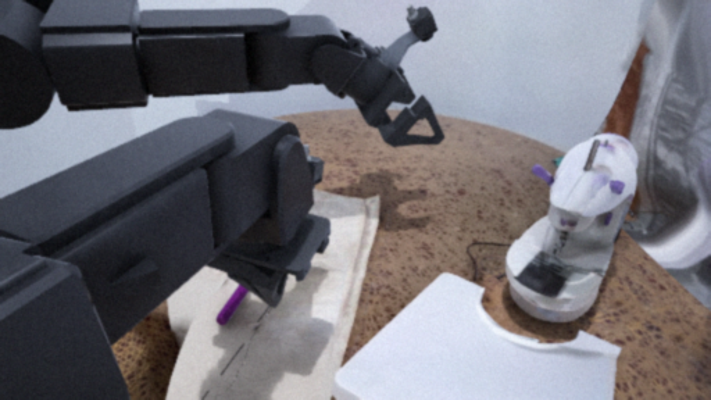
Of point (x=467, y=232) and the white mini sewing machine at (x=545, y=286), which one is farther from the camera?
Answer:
point (x=467, y=232)
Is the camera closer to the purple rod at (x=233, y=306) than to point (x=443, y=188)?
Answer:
yes
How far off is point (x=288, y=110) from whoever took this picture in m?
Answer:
1.098
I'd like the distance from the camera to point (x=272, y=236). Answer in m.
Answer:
0.373
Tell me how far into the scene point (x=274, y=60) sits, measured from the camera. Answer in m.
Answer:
0.514
